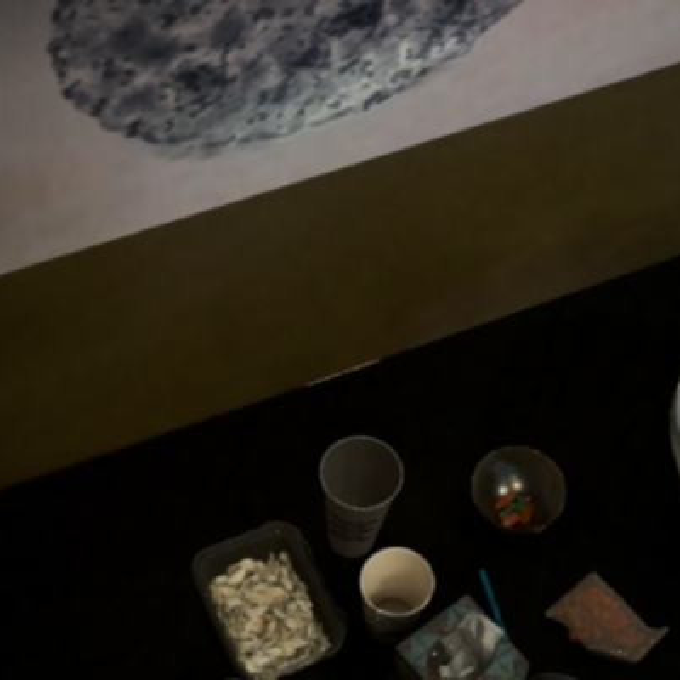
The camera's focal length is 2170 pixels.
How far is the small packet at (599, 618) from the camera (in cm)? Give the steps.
Actual span ≈ 12.3 cm
Edges: (566, 593), (645, 654)
Span in pixels = √((645 - 566)² + (654 - 593)²) = 100 px
Distance from the camera = focal length · actual span / span in pixels = 2170 · 12.3 / 100 = 266.9 cm
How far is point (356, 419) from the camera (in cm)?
279.1
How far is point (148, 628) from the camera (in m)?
2.606
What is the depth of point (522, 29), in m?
2.292
